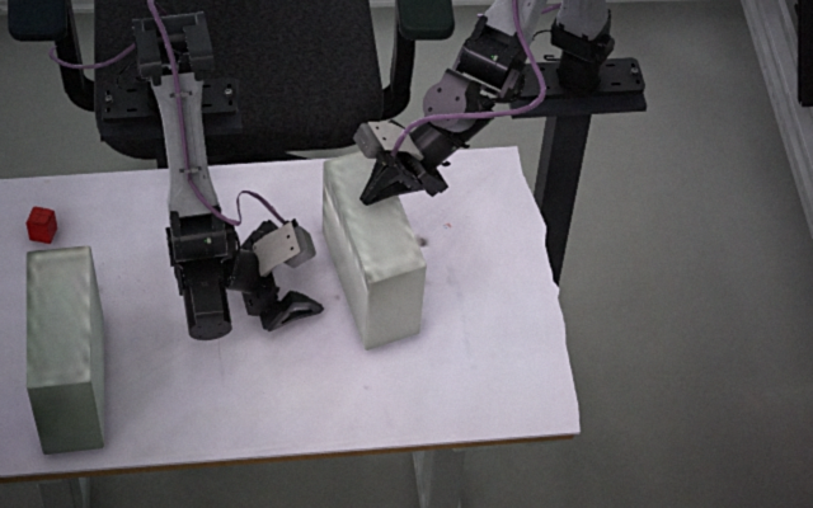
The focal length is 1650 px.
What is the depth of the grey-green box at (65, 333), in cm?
208.5
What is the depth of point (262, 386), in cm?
217.1
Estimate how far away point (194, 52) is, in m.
2.017
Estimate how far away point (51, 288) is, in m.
2.063
